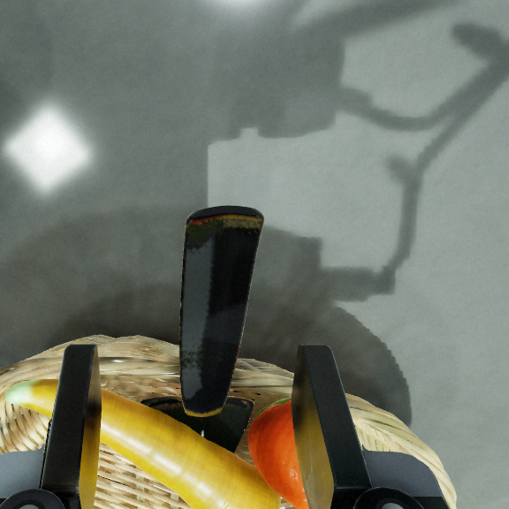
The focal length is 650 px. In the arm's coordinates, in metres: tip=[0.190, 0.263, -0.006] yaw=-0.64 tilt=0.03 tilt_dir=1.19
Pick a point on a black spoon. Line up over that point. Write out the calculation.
Black spoon: pixel (214, 353)
Where the gripper would land: (192, 284)
Error right in the picture ≈ 0.008 m
Error up in the picture ≈ -0.040 m
Picture right, in the arm's axes = (cos(yaw), sin(yaw)) = (cos(-0.64), sin(-0.64)) = (0.802, -0.597)
Picture up, in the arm's axes = (-sin(yaw), cos(yaw)) = (0.597, 0.802)
Move = error right × picture right + error up × picture up = 0.008 × (0.802, -0.597) + (-0.040) × (0.597, 0.802) = (-0.017, -0.037) m
Target = tip + move = (0.190, 0.263) + (-0.017, -0.037) = (0.173, 0.226) m
Distance to move = √((-0.017)² + (-0.037)²) = 0.041 m
Lined up before the move (within 0.02 m)? 0.041 ≥ 0.02, so no
